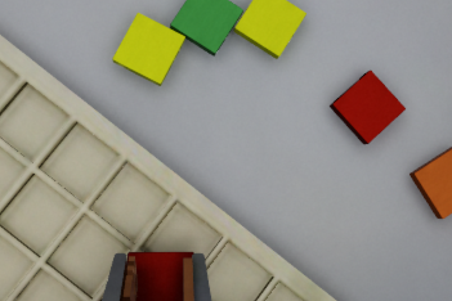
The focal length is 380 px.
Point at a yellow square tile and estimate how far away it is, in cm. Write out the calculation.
Pixel: (276, 25)
Opposite edges: (247, 7), (292, 36)
Apparent size = √((292 - 247)² + (36 - 7)²) = 54 px
Real size ≈ 2.5 cm
Distance = focal length · real size / apparent size = 380 · 2.5 / 54 = 17.6 cm
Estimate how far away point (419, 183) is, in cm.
17.3
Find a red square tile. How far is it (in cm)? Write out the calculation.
Pixel: (375, 108)
Opposite edges: (347, 125), (388, 88)
Apparent size = √((388 - 347)² + (125 - 88)²) = 55 px
Real size ≈ 2.6 cm
Distance = focal length · real size / apparent size = 380 · 2.6 / 55 = 18.0 cm
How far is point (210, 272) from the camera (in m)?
0.165
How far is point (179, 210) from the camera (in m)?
0.167
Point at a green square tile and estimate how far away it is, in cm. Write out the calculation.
Pixel: (210, 22)
Opposite edges: (183, 3), (229, 33)
Apparent size = √((229 - 183)² + (33 - 3)²) = 55 px
Real size ≈ 2.5 cm
Distance = focal length · real size / apparent size = 380 · 2.5 / 55 = 17.3 cm
